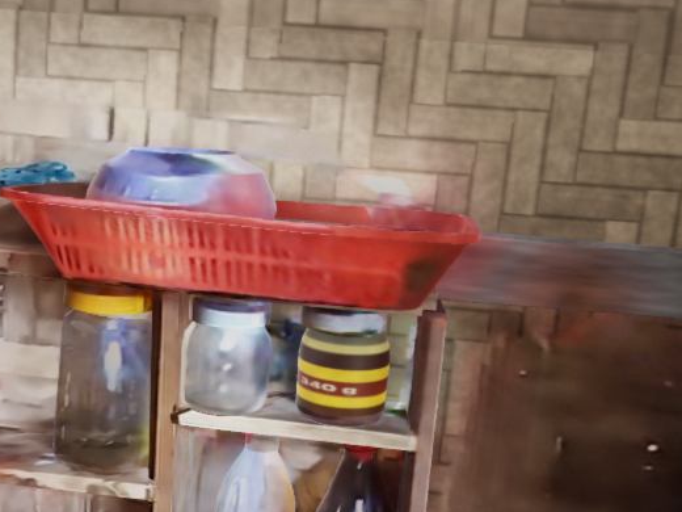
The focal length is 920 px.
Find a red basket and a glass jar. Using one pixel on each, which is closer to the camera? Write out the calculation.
Red basket: pixel (109, 255), depth ≈ 63.5 cm
Glass jar: pixel (209, 360), depth ≈ 70.7 cm
Depths: 63.5 < 70.7
Closer to the camera: red basket
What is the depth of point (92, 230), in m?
0.627
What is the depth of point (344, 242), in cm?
60.2
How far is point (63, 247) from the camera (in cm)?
63.8
